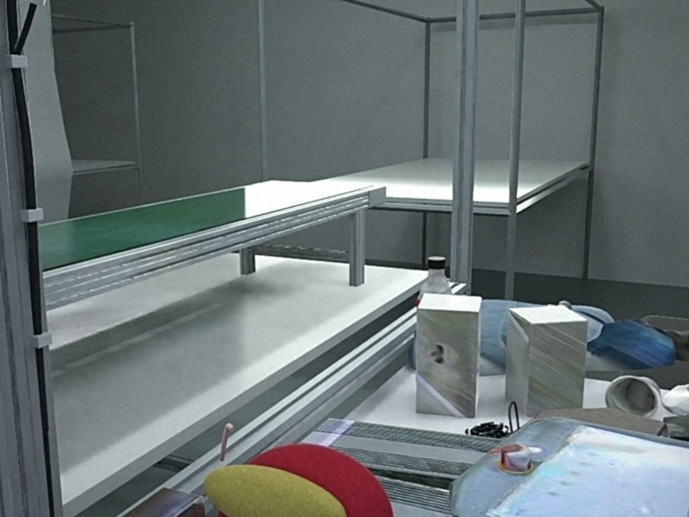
Estimate the true distance between the blue cloth seen at 635,347 and the teach pendant seen at 623,497. A rough figure will do. Write numbers in words.
Seventy-one centimetres
Estimate the true distance between the white box seen at 446,356 and the carton seen at 547,376. A rough figure will do. Write numbers in words.
Sixteen centimetres
Estimate the true distance between the spot at pixel 40,290 and the spot at pixel 484,301. A rough figure will do. Write numbers in words.
Ninety-seven centimetres
Estimate the true distance between the spot at pixel 549,458 and the spot at pixel 587,431. A rough figure will do. Write numbers in words.
Nine centimetres
Estimate the true distance between the spot at pixel 581,332 and the spot at pixel 17,121. A rough figure will do. Write numbers in words.
Eighty-seven centimetres
What's the depth to the blue cloth seen at 635,347? A rough figure will do. Write numbers in words.
One hundred thirty-nine centimetres
Which is further off, the white box seen at 446,356 or the teach pendant seen at 623,497?
The white box
